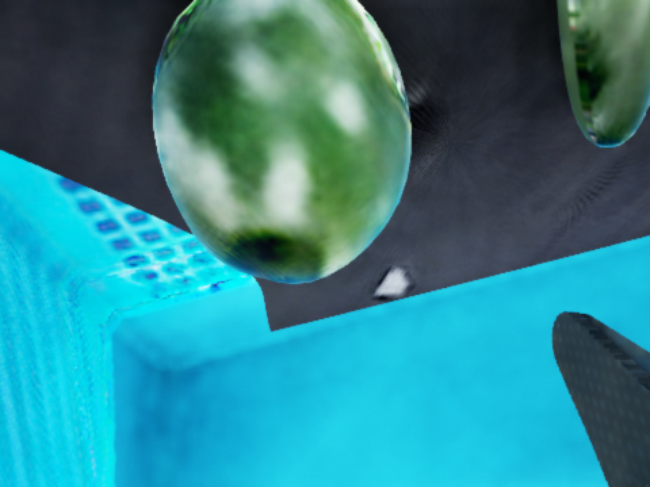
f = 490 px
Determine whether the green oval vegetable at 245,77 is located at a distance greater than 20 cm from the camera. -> no
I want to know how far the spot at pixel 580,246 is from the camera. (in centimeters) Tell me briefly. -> About 22.7 cm.
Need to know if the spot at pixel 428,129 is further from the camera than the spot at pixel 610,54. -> yes
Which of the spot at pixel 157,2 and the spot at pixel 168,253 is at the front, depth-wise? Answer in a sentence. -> The spot at pixel 157,2 is nearer.
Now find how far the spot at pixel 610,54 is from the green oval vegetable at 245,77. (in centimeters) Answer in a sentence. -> It comes to 9.1 cm.
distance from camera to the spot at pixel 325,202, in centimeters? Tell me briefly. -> Approximately 10.1 cm.
